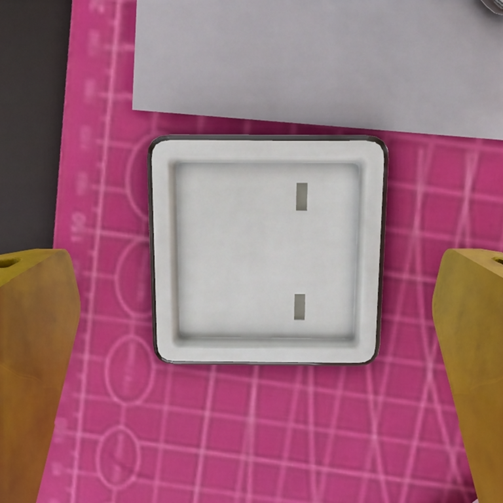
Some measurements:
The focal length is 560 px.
Input: Would a 8 centimeters advance of the TCP along its approach vector fall short of the surface at (437, 39)?
Output: No
Input: Would a 0.8 centimeters advance of the TCP along its approach vector fall short of the white square tile near (260, 285)?
Output: Yes
Input: Would a 7 centimeters advance of the TCP along its approach vector fall short of the surface at (445, 113)?
Output: No
Input: Would a 2 centimeters advance of the TCP along its approach vector fall short of the surface at (166, 428)?
Output: No
Input: Measure the sideways offset of the surface at (166, 428) from the jaws. Report lengths in cm. Digits only. Use signs: + is left.
Output: 2.1
Input: For this frame, decide whether the end effector is aligned with the white square tile near (260, 285) to within 3.1 centimeters.
Output: Yes
Input: left or right of the gripper, the surface at (445, 113)?
Output: right
